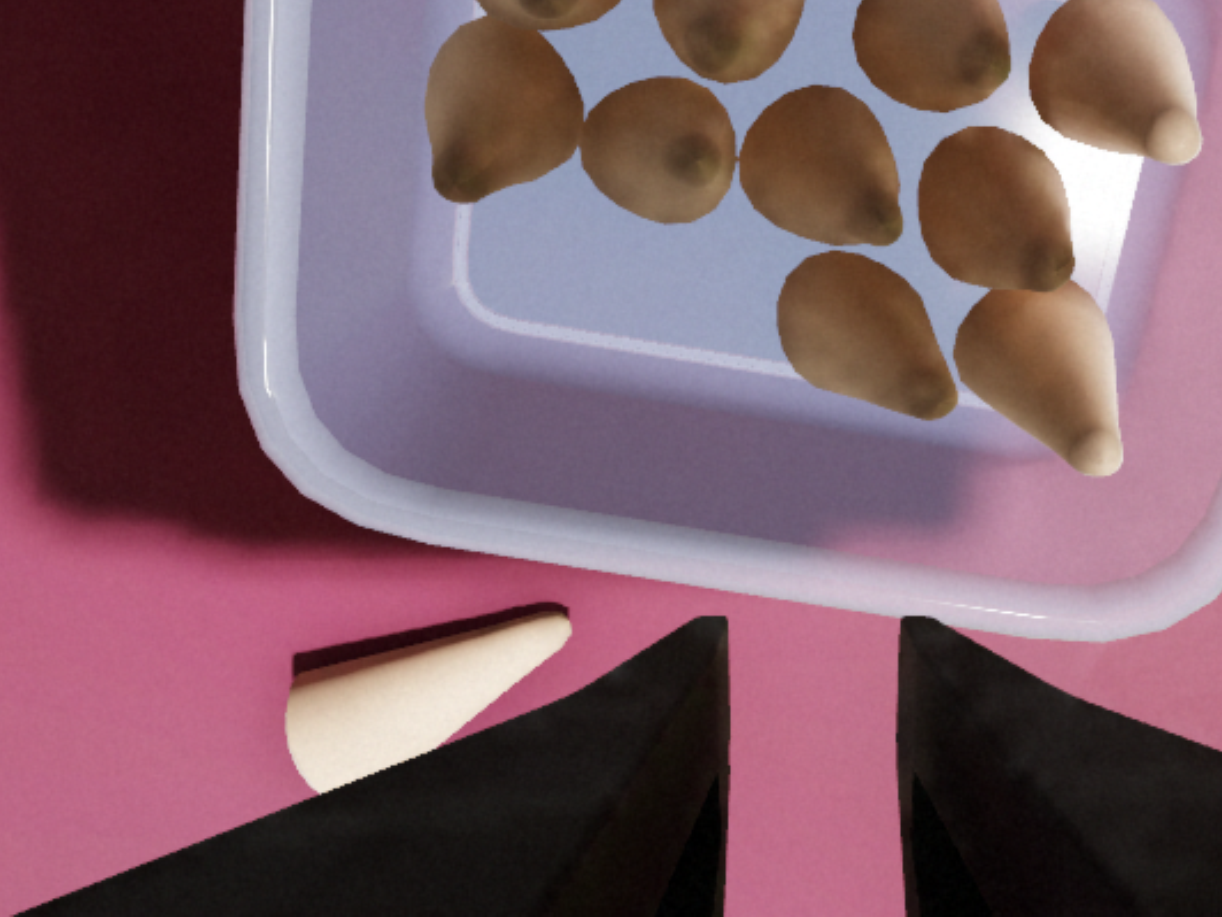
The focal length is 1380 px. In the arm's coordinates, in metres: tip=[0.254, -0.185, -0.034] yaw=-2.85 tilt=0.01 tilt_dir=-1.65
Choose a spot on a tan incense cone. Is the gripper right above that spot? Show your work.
Tan incense cone: pixel (963, 212)
Spot straight below the gripper: (807, 459)
Gap right in the image ≈ 0.017 m
Gap up in the image ≈ 0.032 m
Image right, in the arm's axes = (cos(yaw), sin(yaw)) = (cos(-2.85), sin(-2.85)) = (-0.958, -0.287)
Image up, in the arm's axes = (-sin(yaw), cos(yaw)) = (0.287, -0.958)
Move = gap right · image right + gap up · image up = 0.017 · (-0.958, -0.287) + 0.032 · (0.287, -0.958) = (-0.007, -0.036) m
New position = tip + move = (0.254, -0.185) + (-0.007, -0.036) = (0.247, -0.221) m
Length of the move = √((-0.007)² + (-0.036)²) = 0.037 m
Lined up (within 0.02 m)? 0.037 ≥ 0.02, so no
